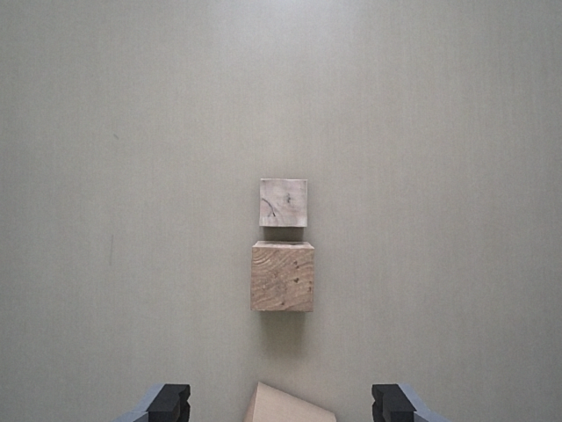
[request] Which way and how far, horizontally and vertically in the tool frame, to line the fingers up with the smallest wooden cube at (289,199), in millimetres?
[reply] In the gripper frame, pointing the fingers straight at the smallest wooden cube at (289,199) calls for a shift of 7 mm right and 95 mm up.
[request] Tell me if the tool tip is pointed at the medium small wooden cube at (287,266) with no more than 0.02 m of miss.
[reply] No
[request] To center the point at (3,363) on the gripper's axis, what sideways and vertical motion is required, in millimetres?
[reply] The in-plane displacement from the gripper axis to the point at (3,363) amounts to 275 mm left and 64 mm down.
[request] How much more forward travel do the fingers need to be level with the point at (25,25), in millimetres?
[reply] Projected onto the approach axis, the distance from the fingertips to the point at (25,25) comes to 131 mm.
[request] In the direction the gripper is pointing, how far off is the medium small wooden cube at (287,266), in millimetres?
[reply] Along where the gripper points, the separation between its tips and the medium small wooden cube at (287,266) is 81 mm.
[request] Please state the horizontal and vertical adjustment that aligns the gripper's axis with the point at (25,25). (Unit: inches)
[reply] In the gripper's frame, pointing the fingers straight at the point at (25,25) calls for a shift of 10.5 in left and 11.0 in up.
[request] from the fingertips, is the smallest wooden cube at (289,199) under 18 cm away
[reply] Yes
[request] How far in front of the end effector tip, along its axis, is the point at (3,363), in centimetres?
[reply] Moving straight along its axis, the tool tip reaches the level of the point at (3,363) after 13.5 cm.
